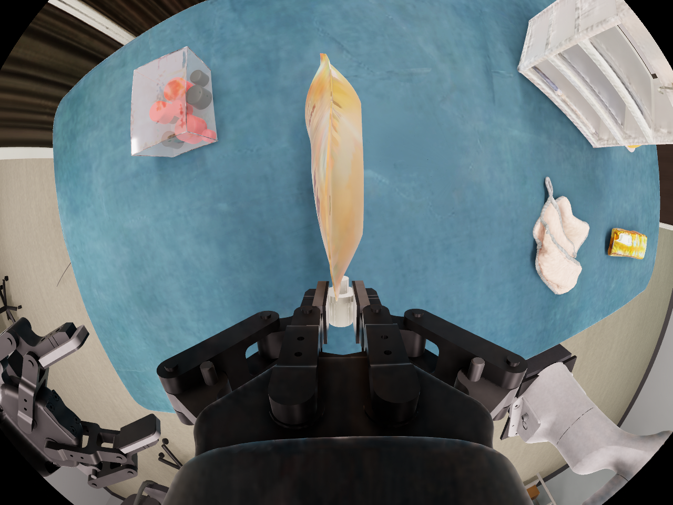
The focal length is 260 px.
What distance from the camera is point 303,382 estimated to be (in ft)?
0.20

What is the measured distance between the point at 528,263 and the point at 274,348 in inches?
15.38

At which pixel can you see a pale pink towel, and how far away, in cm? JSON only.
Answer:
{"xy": [552, 261], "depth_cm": 29.2}

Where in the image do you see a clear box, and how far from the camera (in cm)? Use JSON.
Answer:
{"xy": [170, 86], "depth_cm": 20.0}

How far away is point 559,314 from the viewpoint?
0.35 meters

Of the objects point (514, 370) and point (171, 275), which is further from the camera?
point (171, 275)

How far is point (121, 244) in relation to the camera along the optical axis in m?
0.32

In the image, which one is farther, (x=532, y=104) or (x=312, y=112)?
(x=532, y=104)

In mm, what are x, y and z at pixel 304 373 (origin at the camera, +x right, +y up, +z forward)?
(-9, -32, 65)

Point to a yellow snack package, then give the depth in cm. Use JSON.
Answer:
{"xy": [635, 244], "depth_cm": 28.0}

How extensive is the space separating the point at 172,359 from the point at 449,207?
0.32 m

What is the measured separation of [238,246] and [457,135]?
1.036ft

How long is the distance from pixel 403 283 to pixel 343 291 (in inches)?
8.20

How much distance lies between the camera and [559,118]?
10.77 inches

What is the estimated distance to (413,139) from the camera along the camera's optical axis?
0.956ft

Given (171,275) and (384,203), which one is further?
(171,275)

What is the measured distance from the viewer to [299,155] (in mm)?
296

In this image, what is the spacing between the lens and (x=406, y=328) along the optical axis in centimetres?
10.9

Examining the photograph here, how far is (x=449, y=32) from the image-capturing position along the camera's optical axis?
0.25 meters

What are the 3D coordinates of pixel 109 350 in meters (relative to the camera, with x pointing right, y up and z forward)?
(-0.465, -0.200, 0.372)

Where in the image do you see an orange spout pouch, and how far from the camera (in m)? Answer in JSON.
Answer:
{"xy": [337, 147], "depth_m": 0.088}
